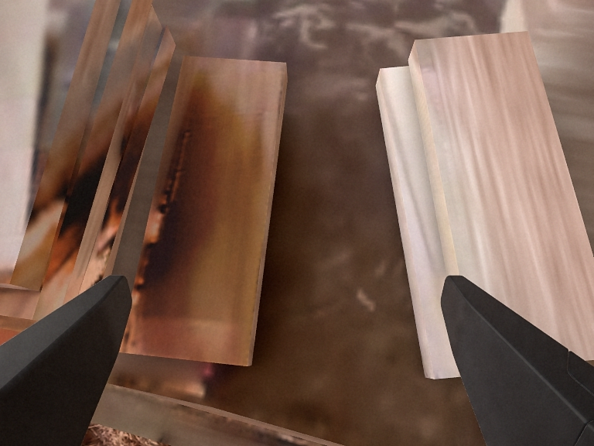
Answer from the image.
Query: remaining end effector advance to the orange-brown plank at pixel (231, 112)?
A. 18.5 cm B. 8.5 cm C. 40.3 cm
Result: A.
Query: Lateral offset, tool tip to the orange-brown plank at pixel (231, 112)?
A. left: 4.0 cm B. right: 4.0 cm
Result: A.
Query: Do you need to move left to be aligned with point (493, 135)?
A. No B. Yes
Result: A.
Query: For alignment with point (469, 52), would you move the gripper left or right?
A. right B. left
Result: A.
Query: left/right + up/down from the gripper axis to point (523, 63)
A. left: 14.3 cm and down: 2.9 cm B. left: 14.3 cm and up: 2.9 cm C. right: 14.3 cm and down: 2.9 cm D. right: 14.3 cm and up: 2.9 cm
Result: D.
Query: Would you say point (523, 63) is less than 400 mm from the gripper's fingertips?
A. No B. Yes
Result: B.
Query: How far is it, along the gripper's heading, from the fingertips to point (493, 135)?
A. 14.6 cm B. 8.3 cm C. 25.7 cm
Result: A.
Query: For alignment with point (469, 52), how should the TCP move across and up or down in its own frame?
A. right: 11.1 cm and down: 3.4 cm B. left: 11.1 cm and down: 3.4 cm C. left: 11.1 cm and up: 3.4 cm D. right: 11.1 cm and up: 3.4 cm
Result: D.
